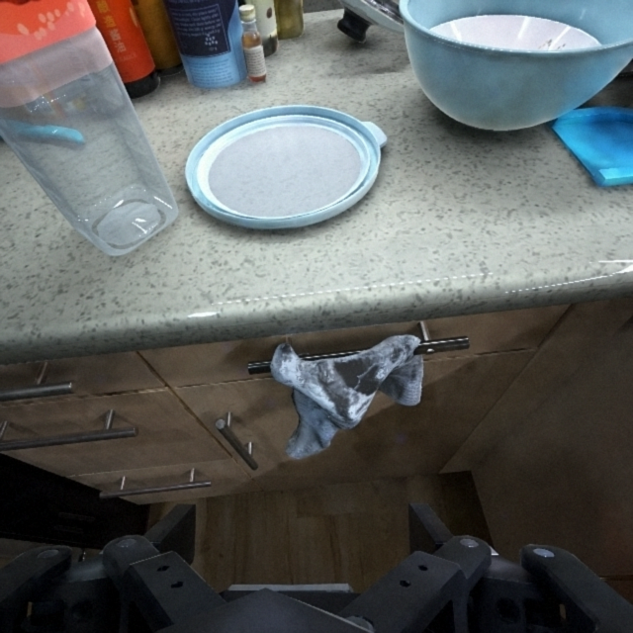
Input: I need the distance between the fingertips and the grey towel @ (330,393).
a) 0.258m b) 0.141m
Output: b
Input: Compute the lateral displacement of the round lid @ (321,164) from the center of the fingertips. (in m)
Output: 0.011m right.
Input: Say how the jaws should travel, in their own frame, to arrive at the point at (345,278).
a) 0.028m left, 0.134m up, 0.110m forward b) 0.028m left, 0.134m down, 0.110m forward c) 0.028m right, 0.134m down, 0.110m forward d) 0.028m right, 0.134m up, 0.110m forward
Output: d
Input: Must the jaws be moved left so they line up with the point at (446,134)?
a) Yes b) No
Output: b
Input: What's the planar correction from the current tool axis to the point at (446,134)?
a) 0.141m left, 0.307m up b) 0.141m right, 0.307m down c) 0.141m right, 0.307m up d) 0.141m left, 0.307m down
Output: c
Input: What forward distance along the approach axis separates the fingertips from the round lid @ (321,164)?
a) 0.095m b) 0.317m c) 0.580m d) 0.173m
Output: d
